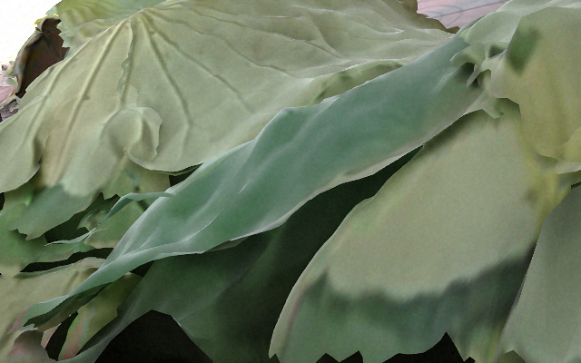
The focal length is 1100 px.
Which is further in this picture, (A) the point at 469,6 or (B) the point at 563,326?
(A) the point at 469,6

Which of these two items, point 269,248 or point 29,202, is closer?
point 269,248

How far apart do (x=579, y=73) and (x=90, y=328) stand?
0.398 meters

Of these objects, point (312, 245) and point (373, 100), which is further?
point (373, 100)

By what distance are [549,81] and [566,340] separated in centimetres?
17.5

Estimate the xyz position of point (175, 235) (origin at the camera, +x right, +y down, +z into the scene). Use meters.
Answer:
(-0.074, 0.035, 0.710)

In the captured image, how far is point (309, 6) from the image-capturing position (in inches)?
44.42

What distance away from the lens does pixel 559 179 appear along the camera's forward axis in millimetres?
501

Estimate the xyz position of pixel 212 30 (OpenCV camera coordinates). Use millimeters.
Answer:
(-74, -145, 1059)

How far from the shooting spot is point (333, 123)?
2.243 ft

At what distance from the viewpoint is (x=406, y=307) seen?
534 millimetres

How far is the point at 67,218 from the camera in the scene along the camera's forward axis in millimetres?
866

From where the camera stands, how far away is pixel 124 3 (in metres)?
1.145

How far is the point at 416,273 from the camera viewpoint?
1.785ft

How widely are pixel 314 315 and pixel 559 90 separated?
166 millimetres

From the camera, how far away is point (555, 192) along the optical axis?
49.4cm

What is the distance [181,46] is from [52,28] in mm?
728
